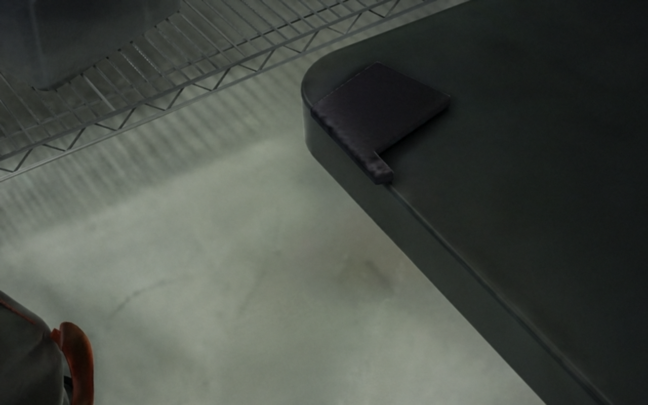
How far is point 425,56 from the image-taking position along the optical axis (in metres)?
0.29

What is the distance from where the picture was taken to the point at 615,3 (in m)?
0.31

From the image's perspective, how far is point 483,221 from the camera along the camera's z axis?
249mm

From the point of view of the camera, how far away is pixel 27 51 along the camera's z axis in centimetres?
128.3

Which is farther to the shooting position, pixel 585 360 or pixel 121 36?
pixel 121 36

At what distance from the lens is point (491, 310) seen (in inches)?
9.35

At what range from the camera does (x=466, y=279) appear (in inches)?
9.54

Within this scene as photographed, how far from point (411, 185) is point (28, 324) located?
0.82 meters

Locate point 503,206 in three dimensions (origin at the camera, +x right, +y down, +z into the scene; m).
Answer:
(0.038, 0.001, 0.252)

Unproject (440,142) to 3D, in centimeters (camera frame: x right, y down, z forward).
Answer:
(2.6, -1.4, 27.0)

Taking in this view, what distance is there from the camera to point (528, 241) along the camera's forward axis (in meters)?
0.24

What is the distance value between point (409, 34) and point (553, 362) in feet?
0.36

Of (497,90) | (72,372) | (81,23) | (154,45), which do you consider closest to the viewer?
(497,90)

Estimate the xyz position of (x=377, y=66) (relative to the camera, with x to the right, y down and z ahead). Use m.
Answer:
(0.013, -0.033, 0.287)

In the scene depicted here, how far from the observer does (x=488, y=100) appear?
280mm

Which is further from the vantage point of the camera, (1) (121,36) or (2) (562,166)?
(1) (121,36)

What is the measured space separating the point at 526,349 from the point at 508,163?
0.05 metres

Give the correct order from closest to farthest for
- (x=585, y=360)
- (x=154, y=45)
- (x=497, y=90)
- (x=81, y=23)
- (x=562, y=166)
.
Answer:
1. (x=585, y=360)
2. (x=562, y=166)
3. (x=497, y=90)
4. (x=81, y=23)
5. (x=154, y=45)

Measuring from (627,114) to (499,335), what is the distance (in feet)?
0.22

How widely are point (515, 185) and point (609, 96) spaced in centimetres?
4.0

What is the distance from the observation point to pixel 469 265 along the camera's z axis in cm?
24.0

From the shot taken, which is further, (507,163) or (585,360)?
(507,163)
